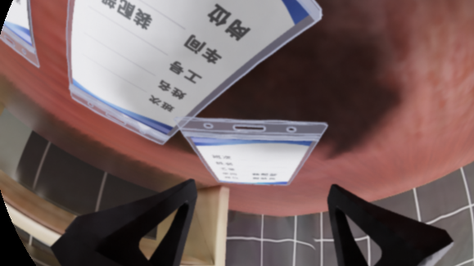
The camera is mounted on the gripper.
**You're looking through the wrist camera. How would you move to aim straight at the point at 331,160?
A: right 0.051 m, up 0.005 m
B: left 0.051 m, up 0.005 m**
A

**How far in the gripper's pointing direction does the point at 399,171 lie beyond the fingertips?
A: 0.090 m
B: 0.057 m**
B

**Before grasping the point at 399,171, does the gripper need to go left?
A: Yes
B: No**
B

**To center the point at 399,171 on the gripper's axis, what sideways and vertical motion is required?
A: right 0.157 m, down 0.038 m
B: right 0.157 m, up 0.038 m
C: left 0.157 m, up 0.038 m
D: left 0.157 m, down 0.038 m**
A

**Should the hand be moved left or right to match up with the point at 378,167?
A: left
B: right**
B

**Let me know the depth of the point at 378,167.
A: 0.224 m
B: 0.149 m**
B

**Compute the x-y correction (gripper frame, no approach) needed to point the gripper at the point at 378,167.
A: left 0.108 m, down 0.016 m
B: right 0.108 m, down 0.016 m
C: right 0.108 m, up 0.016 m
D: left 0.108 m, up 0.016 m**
B

